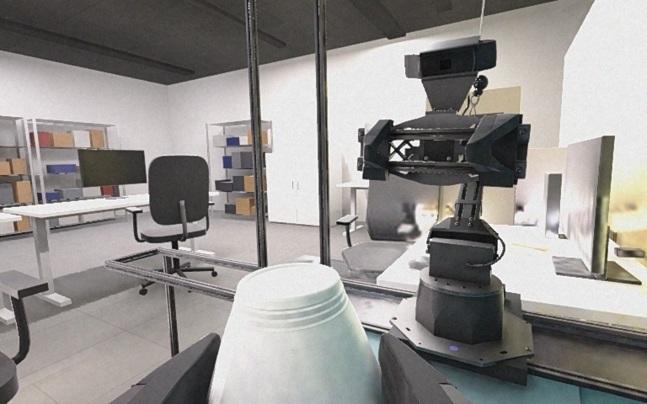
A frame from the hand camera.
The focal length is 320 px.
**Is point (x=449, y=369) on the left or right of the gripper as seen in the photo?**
To bring the tool in line with point (x=449, y=369), nudge it right.

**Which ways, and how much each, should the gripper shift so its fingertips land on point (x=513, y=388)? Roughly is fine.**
Using the gripper's own axes, the move from the fingertips to point (x=513, y=388) is 0.26 m to the right, 0.26 m down and 0.25 m forward.

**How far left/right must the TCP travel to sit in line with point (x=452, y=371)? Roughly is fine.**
The side-to-side move that centers the gripper on point (x=452, y=371) is 0.19 m to the right.

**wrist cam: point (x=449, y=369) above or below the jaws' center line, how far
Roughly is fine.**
On the wrist cam picture, point (x=449, y=369) is away from where the fingers aim, vertically, by 0.27 m down.

